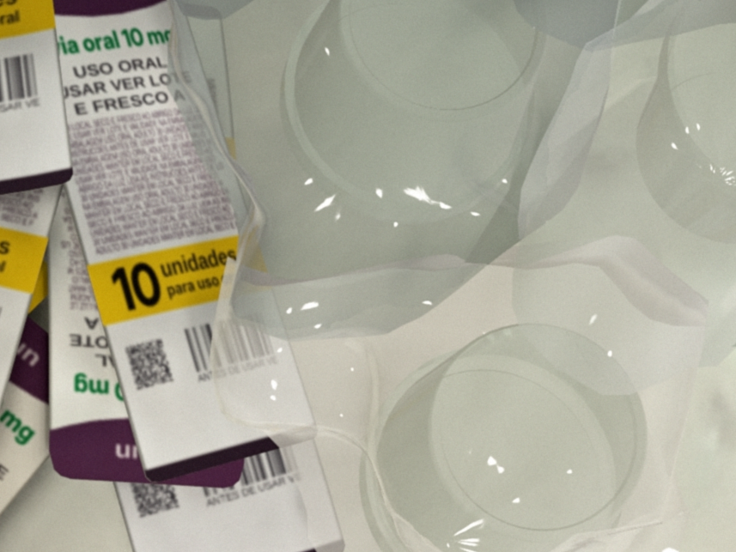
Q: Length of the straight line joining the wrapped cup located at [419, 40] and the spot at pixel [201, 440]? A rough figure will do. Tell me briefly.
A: 9 cm or so.
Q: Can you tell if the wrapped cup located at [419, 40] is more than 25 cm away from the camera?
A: yes
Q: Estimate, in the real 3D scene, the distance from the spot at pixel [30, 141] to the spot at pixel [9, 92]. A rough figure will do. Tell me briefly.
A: Straight line: 1 cm.
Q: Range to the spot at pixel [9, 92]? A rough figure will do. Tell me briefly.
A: About 43 cm from the camera.
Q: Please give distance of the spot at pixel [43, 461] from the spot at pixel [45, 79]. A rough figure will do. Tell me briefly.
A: Roughly 7 cm in a straight line.
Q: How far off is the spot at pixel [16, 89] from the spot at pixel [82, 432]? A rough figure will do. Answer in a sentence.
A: They're about 7 cm apart.
